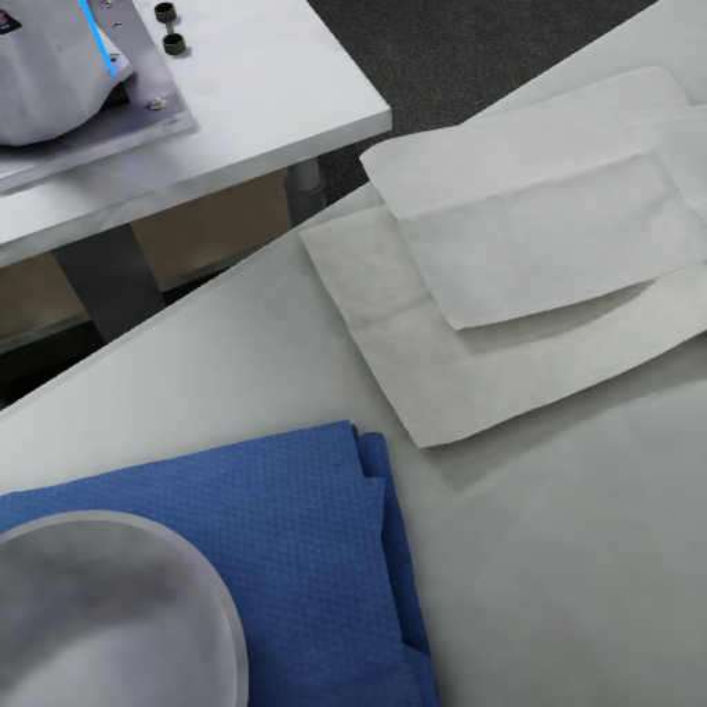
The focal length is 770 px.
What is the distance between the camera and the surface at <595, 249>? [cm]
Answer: About 39.4 cm
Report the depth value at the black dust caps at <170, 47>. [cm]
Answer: About 78.6 cm
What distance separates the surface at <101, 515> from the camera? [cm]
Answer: About 29.0 cm
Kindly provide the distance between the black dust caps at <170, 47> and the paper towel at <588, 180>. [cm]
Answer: About 53.1 cm
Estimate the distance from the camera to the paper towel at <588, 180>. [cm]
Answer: About 42.1 cm
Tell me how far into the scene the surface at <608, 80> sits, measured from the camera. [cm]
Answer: About 47.3 cm
